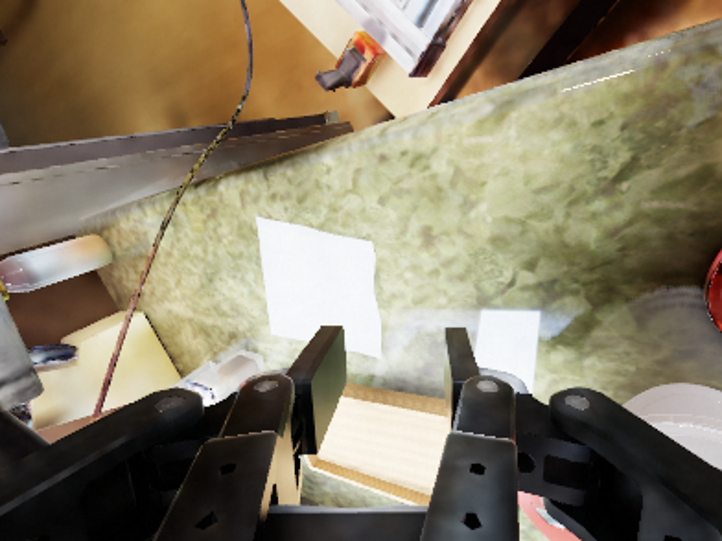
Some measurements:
(1) Camera distance of the paper at pixel [336, 275]? (in cm) No need to be exact. Answer in JSON.
Solution: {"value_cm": 44}
(2) Depth to point [273, 276], please. (in cm) No need to be exact. Answer in JSON.
Solution: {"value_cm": 51}
(3) Checking: how far is the wooden tray wall at pixel [435, 411] from my camera right now? (in cm) No need to be exact. Answer in JSON.
Solution: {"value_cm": 41}
(4) How far away does the bottle at pixel [19, 267] sit from the point where this was shot? (in cm) No need to be exact. Answer in JSON.
Solution: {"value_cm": 70}
(5) Point [536, 348] vs point [582, 10]: is the first one nearer the camera? Answer in JSON.
Solution: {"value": true}
(6) What depth would a depth sensor at the camera report for point [2, 137]? (in cm) No need to be exact. Answer in JSON.
Solution: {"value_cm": 24}
(7) Which sits further from the lens, point [501, 142] or point [87, 194]? Answer in JSON.
Solution: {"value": "point [87, 194]"}
